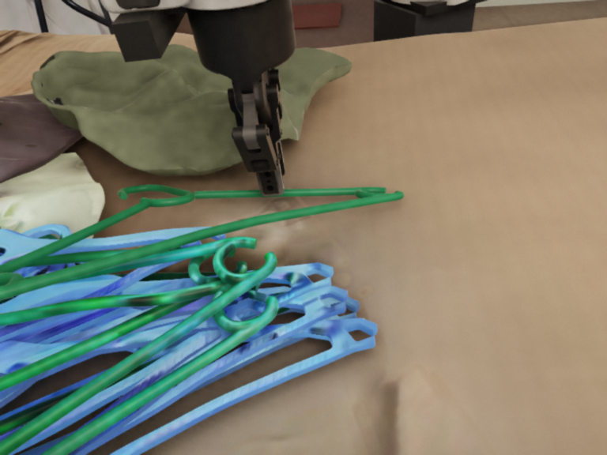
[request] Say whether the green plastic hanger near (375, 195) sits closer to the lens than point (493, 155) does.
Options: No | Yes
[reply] Yes
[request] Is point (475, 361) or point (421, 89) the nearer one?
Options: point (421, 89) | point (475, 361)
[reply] point (475, 361)
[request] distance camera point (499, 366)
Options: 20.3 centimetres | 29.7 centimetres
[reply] 29.7 centimetres
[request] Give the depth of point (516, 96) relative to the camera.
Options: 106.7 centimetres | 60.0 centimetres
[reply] 60.0 centimetres
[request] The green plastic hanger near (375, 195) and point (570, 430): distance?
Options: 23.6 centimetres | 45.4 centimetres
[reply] 23.6 centimetres
